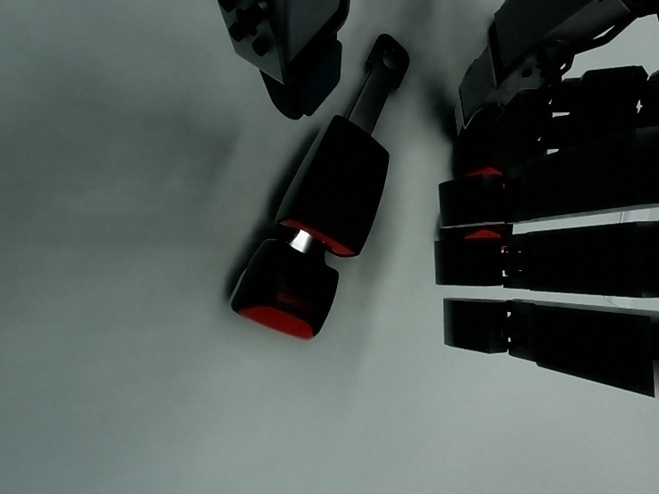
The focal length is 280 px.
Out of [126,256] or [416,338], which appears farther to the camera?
[416,338]

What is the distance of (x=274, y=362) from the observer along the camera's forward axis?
7.08 inches

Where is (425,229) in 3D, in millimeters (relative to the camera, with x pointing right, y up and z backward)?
(78, 14, -230)

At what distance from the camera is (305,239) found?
171mm

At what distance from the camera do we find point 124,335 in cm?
14.6

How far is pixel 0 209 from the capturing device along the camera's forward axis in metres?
0.126

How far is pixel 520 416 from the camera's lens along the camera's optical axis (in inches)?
11.42

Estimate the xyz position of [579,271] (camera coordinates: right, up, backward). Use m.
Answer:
(0.096, -0.009, -0.109)

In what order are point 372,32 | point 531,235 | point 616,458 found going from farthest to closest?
1. point 616,458
2. point 372,32
3. point 531,235

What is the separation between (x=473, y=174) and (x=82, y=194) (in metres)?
0.254

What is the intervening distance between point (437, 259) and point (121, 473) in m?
0.201

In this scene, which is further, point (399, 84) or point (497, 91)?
point (399, 84)

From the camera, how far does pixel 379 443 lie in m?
0.216

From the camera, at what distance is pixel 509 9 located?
0.478 ft

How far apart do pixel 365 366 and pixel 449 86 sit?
23.5cm

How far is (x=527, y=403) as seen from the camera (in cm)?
29.5

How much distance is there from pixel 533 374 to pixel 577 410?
0.109 metres
